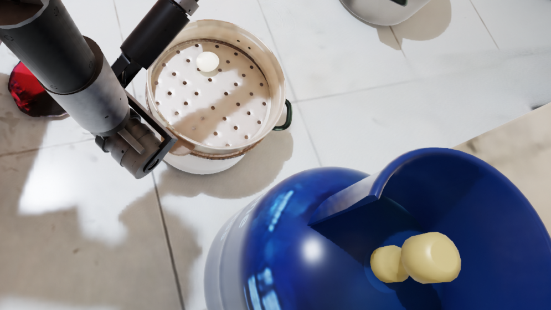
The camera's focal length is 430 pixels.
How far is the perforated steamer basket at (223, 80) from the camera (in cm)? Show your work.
Actual span ~ 28.4 cm
Opposite edges: (147, 92), (285, 81)
Apparent span = sqrt((285 - 147)**2 + (92 - 81)**2) = 138 px
Distance = focal length * actual span / apparent span = 430 * 28.4 / 138 = 88.5 cm
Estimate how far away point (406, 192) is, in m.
0.552
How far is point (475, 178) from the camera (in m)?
0.464
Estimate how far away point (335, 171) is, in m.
0.613
